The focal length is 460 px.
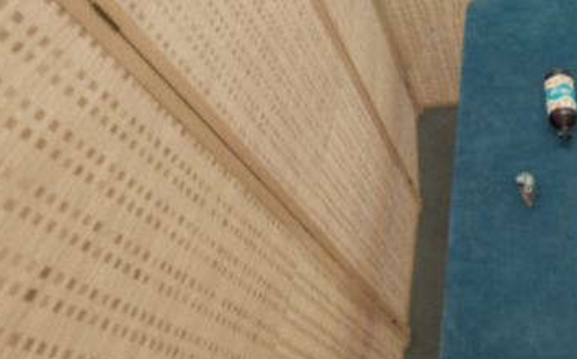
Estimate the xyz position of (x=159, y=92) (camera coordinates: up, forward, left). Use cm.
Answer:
(12.2, 63.5, 16.4)

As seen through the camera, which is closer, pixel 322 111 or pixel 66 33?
pixel 66 33

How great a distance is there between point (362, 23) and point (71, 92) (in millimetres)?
1083

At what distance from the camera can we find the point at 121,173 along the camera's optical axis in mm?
603

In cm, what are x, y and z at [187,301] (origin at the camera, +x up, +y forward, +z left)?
(-16.2, 72.1, 13.2)

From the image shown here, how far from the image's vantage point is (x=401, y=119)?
1.788 m

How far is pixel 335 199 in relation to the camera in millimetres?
1150

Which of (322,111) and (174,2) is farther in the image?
(322,111)

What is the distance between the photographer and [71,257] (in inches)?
22.19

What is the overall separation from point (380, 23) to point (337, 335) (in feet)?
3.632

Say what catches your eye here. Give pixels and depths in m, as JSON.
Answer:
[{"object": "dark brown bottle", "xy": [556, 87], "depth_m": 1.033}]

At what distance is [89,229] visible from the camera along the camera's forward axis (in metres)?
0.577

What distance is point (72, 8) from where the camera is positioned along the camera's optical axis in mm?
521

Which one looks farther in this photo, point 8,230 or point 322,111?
point 322,111

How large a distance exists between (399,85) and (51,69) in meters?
1.549

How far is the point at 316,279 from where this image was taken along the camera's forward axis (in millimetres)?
1064

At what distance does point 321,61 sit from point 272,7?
9.10 inches

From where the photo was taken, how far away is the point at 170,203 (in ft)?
2.213
